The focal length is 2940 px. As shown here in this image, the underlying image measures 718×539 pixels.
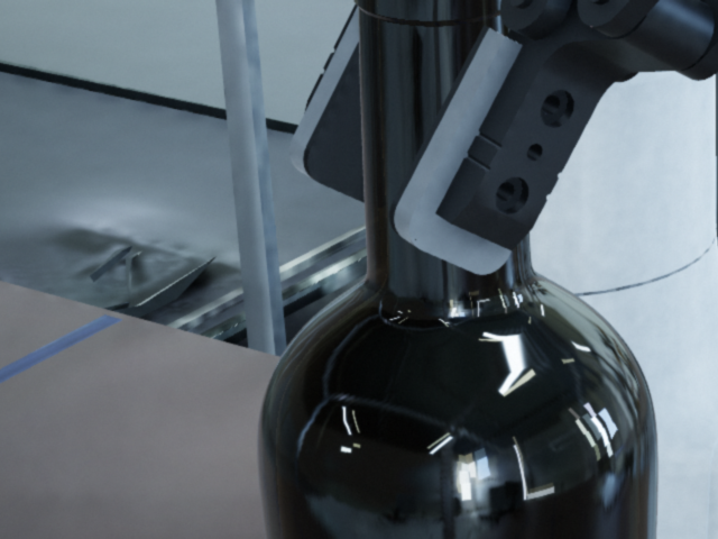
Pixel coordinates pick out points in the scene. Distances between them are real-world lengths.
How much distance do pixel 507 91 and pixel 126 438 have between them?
75.8cm

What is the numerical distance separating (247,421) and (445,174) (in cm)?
75.5

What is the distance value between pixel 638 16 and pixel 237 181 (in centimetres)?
170.0

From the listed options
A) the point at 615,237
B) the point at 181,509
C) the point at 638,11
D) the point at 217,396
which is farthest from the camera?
the point at 217,396

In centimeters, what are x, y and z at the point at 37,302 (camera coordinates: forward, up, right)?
(136.2, -1.5, -14.9)

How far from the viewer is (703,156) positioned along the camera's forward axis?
3.043ft

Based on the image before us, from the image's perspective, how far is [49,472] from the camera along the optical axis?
3.920ft

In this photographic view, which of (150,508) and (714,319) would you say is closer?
(714,319)

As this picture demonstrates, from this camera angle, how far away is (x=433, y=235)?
48.5 centimetres

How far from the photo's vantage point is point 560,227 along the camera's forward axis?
0.905 meters

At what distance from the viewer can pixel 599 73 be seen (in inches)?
18.85

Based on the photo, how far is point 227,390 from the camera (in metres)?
1.261

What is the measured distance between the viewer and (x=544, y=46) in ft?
1.559

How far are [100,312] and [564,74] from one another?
0.885 meters

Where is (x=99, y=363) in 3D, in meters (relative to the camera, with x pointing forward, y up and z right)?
(1.294, -0.041, -0.114)

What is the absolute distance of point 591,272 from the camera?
2.991 feet

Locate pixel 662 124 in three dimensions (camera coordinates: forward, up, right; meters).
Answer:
(0.905, 0.045, 0.093)

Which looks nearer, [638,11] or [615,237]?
[638,11]

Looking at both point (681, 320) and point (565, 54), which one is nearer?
point (565, 54)

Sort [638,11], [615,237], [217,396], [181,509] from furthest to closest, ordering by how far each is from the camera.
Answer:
[217,396]
[181,509]
[615,237]
[638,11]

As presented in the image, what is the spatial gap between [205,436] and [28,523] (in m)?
0.098

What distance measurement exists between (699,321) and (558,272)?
6.0 centimetres

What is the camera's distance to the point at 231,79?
212.4 centimetres
